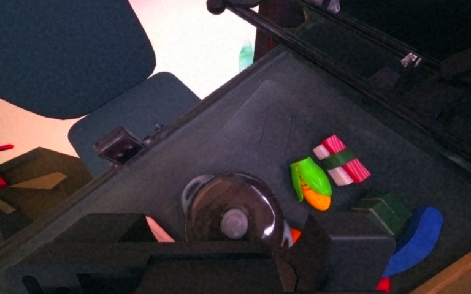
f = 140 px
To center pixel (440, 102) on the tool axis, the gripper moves 35.7 cm right and 12.8 cm up.
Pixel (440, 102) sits 40.5 cm from the gripper's fingertips.
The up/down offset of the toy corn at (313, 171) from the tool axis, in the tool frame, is 3.5 cm up.
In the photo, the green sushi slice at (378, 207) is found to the right of the gripper.
